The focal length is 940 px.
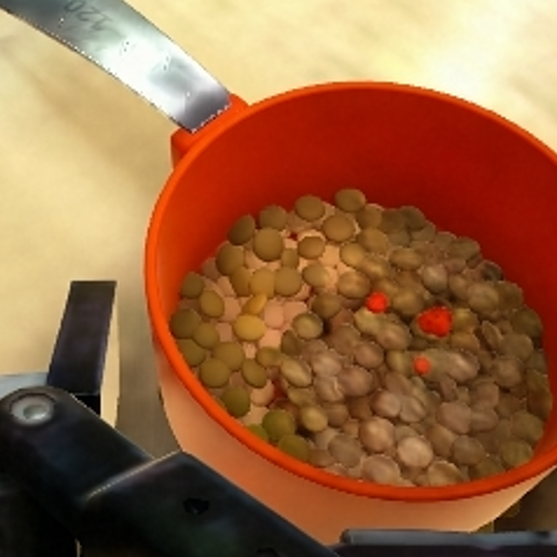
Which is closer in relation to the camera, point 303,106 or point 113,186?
point 303,106

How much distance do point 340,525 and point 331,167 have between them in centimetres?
6.9

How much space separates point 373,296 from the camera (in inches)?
6.80

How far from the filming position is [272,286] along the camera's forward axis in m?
0.17

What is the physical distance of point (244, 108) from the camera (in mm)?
157

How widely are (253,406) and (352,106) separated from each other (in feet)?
0.18

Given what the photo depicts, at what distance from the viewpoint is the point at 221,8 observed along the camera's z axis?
0.719 ft

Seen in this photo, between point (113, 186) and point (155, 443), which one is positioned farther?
point (113, 186)

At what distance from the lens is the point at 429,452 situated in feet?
0.52

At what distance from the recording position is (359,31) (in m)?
0.22

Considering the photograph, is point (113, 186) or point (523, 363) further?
point (113, 186)

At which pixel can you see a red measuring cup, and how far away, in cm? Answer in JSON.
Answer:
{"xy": [232, 167], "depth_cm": 16.5}

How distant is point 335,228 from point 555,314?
0.04 meters

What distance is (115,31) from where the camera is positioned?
16.5 cm

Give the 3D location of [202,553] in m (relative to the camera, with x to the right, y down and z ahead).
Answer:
(-0.007, 0.024, 0.084)

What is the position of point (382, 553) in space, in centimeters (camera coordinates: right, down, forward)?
(1.0, 2.7, 9.5)

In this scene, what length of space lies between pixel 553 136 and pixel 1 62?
0.12 metres

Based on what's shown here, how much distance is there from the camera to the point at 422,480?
160mm
